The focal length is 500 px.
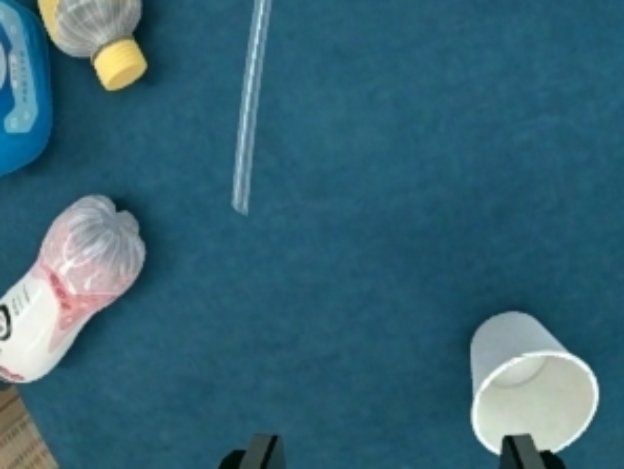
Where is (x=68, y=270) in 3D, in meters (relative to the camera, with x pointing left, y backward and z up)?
(0.155, -0.296, -0.026)

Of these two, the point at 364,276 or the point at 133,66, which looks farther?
the point at 364,276

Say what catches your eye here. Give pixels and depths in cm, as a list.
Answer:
- clear straw (240, 165): 31.9 cm
- white paper cup (530, 373): 32.4 cm

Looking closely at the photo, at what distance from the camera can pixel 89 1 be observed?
26.1cm

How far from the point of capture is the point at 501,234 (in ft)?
1.02

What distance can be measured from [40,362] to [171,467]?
146 mm

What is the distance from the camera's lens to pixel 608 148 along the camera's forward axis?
11.21 inches

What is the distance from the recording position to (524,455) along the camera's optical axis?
109 millimetres

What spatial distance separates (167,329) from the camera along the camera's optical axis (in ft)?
1.21

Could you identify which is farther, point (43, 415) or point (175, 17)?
point (43, 415)

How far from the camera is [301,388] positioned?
0.36 metres

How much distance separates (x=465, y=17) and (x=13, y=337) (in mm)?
382

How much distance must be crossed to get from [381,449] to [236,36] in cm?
31.4

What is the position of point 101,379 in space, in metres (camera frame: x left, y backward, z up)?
(0.180, -0.395, -0.124)

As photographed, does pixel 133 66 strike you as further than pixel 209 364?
No

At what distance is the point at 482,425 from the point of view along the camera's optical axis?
0.885 ft

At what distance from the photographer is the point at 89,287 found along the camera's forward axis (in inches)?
11.93

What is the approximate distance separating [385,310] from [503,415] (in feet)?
0.35
